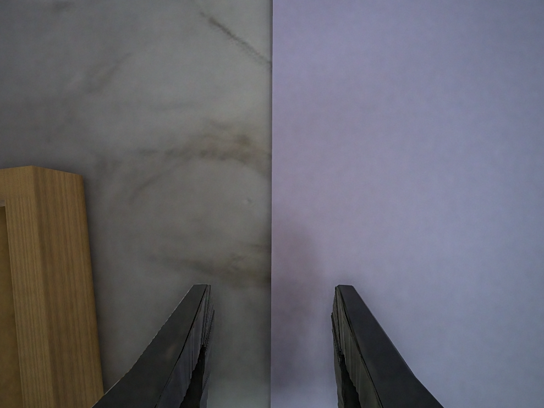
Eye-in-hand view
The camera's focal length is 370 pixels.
- the depth at the wooden tray located at 66,304? I need it in mm.
= 105
- Estimate the distance from the camera to the spot at pixel 308,22. I need it in mm.
= 119
- What depth does the camera see the spot at pixel 161,51 at? I need it in mm.
= 122
- Checking: how far is the spot at pixel 98,85 from my camera right now? I need it in mm.
= 122
- Camera distance of the spot at pixel 47,335? I need it in mm.
= 95
- Is the camera more than 300 mm away from the spot at pixel 109,339? Yes or no?
= no
- Can you measure the spot at pixel 109,339 to the spot at pixel 161,51? I need it in mm.
= 96
